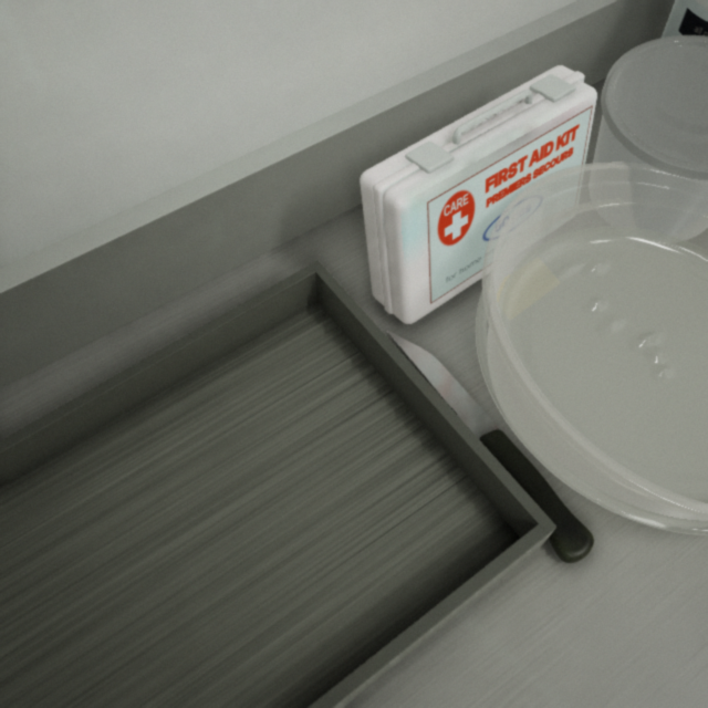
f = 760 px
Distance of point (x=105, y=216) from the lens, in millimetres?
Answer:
It's 503mm away.
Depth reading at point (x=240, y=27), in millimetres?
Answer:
Looks like 458mm.
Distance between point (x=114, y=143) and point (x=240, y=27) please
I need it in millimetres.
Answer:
Approximately 104mm.
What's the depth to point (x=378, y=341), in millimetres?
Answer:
508mm or so.
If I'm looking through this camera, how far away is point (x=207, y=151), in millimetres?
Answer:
Estimated at 514mm.
